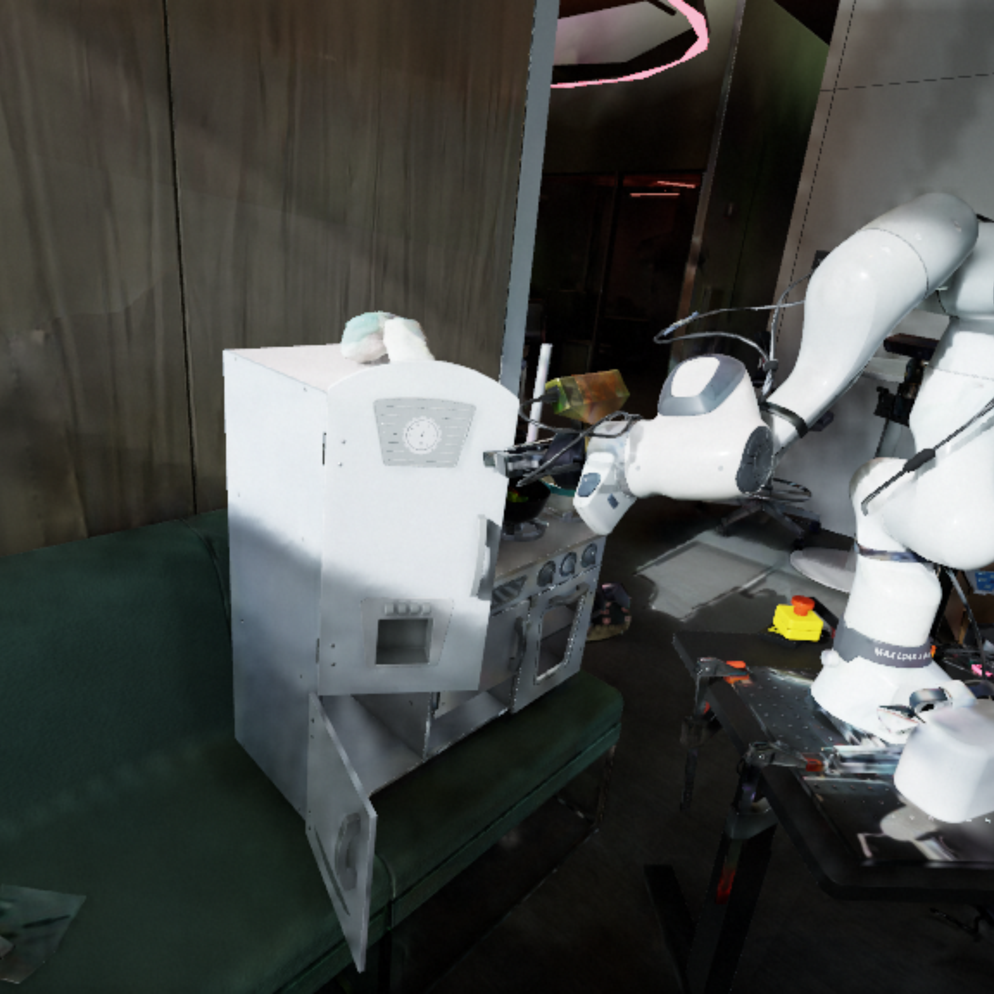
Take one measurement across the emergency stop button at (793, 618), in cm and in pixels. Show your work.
True size: about 10.5 cm
Opposite edges: (785, 646), (800, 595)
Apparent size = sqrt((800 - 785)^2 + (646 - 595)^2) = 53 px
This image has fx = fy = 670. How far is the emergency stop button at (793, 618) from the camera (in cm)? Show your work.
Distance from the camera = focal length * true size / apparent size = 670 * 10.5 / 53 = 132.7 cm
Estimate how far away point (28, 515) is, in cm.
127.0
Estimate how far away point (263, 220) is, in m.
1.432
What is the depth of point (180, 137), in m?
1.270
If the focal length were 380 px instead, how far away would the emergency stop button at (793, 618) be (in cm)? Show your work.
Distance from the camera = focal length * true size / apparent size = 380 * 10.5 / 53 = 75.3 cm
